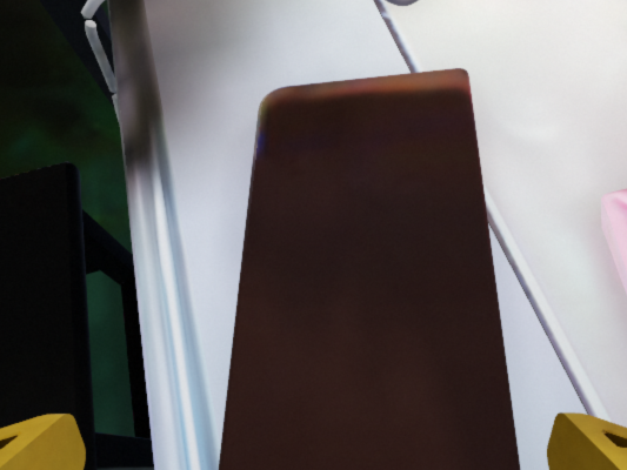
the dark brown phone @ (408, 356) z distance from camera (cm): 13
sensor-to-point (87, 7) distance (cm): 21
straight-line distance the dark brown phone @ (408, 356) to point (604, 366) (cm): 6
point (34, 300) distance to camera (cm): 49
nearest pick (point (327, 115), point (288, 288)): point (288, 288)
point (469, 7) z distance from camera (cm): 20
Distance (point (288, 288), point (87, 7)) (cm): 17
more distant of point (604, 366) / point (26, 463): point (604, 366)
